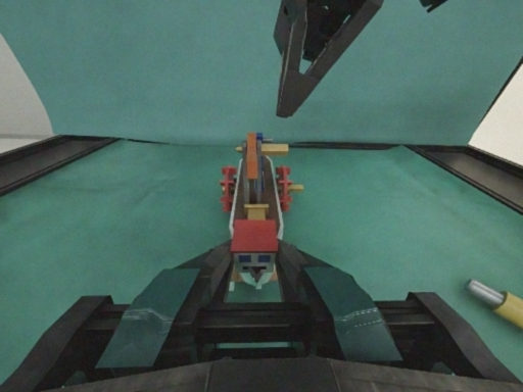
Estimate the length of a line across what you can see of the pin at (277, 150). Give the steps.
Actual span ~ 2.5 cm
Edge pixels: (261, 150), (287, 150)
Apparent span = 287 - 261 = 26 px
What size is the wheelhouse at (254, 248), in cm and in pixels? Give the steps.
Actual span ~ 3.5 cm
Edge pixels: (254, 219), (254, 266)
Apparent span = 266 - 219 = 47 px
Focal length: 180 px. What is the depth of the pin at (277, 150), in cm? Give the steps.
Distance from the camera = focal length * actual span / apparent span = 180 * 2.5 / 26 = 17.3 cm
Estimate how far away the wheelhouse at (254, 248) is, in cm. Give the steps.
Distance from the camera = focal length * actual span / apparent span = 180 * 3.5 / 47 = 13.4 cm
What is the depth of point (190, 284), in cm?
6.9
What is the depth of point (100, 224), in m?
0.254
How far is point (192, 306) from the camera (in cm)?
6.4
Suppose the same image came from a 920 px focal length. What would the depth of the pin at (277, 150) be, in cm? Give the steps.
Distance from the camera = focal length * actual span / apparent span = 920 * 2.5 / 26 = 88.5 cm
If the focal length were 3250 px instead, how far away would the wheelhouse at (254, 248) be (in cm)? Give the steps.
Distance from the camera = focal length * actual span / apparent span = 3250 * 3.5 / 47 = 242.0 cm
